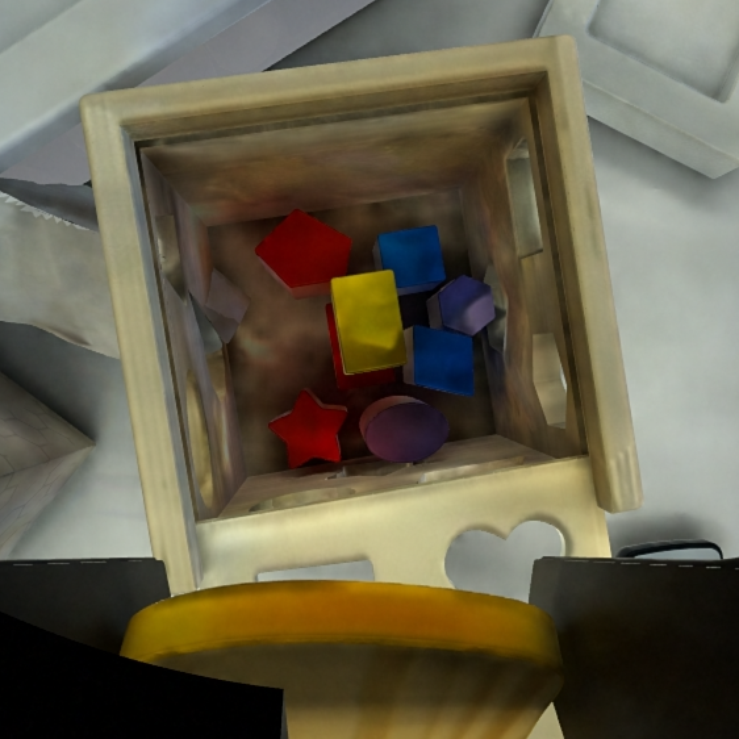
Please report the distance between the lens and the yellow oblong block near (370, 325). Measure in centimetres.

25.3 cm.

How far off is the red star block near (308, 441) from whoever took this picture, in centimetres?

29.0 cm.

Tell me the distance between the camera and the spot at (141, 254). Measure in centimetres.

19.0 cm.

camera to the blue square block near (409, 263) distance pls
Measure in centimetres.

29.3 cm.

I'm wondering how far the spot at (141, 254) is from the blue square block near (409, 263). Measure in centimetres.

13.0 cm.

